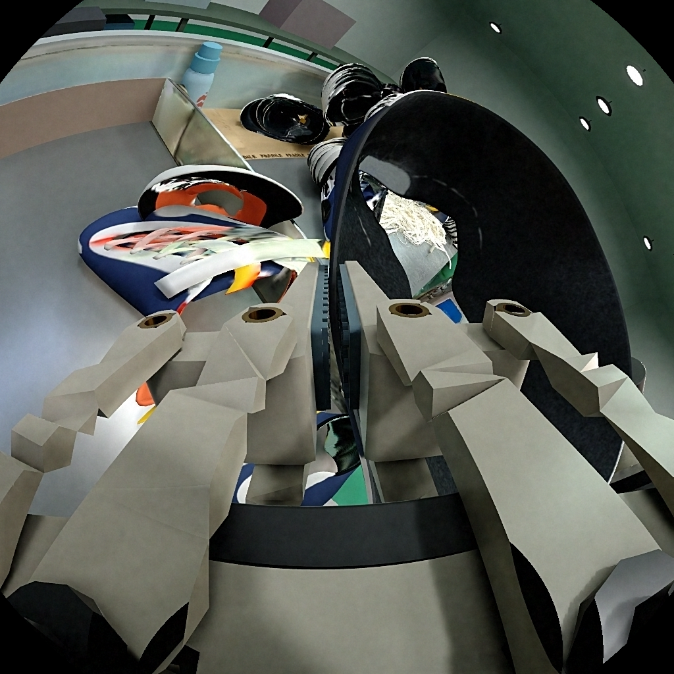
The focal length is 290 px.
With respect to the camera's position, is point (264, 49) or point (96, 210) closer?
point (96, 210)

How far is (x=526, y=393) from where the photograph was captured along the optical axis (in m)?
0.131

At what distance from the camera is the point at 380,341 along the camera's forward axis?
0.040 meters

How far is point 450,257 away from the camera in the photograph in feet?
3.471

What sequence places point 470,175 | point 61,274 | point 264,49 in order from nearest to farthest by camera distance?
point 470,175, point 61,274, point 264,49

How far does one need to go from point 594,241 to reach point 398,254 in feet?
2.316

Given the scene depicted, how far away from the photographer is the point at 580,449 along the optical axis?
0.336 feet

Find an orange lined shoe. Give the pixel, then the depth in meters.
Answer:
(135, 265), 0.274 meters

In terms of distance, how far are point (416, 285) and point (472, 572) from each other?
818mm

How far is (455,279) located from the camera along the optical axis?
0.609 ft

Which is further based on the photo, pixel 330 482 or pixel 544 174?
pixel 330 482

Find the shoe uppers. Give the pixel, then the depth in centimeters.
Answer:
(370,92), 64.4 centimeters

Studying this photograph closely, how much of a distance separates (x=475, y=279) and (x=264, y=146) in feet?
2.239

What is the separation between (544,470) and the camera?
1.5cm

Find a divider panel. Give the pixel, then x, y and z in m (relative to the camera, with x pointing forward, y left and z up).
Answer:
(176, 123), at (0.392, 0.308, 0.410)

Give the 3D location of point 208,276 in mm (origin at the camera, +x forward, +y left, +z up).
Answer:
(278, 134, 63)

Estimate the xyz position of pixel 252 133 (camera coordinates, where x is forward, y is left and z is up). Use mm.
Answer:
(603, 219, 528)

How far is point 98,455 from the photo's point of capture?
0.233 m

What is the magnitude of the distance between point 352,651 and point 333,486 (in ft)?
1.165

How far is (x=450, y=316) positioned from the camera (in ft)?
4.711
